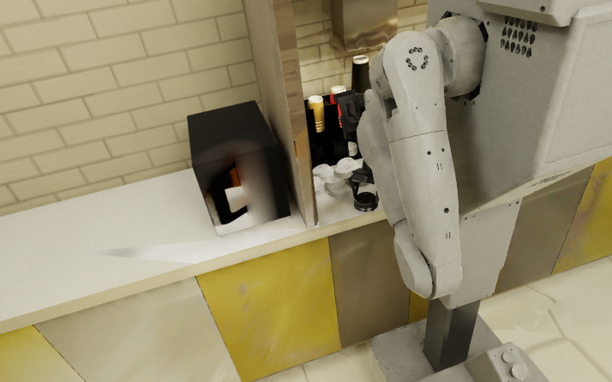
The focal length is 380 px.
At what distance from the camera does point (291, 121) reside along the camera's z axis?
103.4 centimetres

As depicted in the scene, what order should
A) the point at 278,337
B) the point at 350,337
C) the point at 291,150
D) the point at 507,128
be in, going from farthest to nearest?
the point at 350,337 > the point at 278,337 > the point at 291,150 > the point at 507,128

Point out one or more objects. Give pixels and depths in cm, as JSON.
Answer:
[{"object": "black box", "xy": [237, 165], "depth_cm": 113.5}]

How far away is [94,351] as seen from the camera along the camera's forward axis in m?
1.291

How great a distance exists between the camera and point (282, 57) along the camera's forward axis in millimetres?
934

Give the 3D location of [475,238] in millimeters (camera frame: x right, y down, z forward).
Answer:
(449, 126, 1007)

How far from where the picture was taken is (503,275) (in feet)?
5.878

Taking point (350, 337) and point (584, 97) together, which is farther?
point (350, 337)

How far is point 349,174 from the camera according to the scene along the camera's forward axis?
1.409 m

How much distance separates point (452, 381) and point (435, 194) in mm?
849

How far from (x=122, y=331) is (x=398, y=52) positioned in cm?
122.6

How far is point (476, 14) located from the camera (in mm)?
704

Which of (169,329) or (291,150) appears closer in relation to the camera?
(291,150)

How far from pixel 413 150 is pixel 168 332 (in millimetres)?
1104

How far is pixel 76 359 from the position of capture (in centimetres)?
128.6

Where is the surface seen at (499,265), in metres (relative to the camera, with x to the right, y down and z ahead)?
(0.566, 0.217, 1.110)

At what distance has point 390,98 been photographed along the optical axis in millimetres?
810

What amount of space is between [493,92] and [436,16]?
0.751ft
